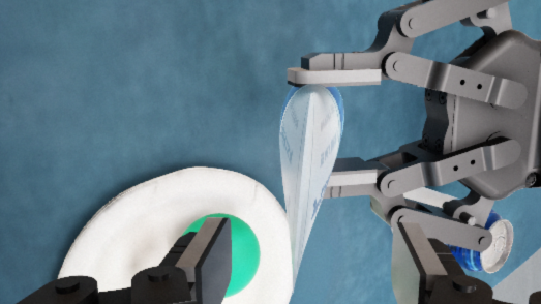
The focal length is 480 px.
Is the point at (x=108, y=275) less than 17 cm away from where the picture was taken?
no

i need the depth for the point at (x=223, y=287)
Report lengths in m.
It's about 0.146 m away.

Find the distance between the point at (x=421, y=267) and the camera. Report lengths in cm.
About 11.6 cm.

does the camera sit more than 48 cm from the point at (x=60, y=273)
no

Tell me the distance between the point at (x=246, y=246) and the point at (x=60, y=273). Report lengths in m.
approx 0.124 m

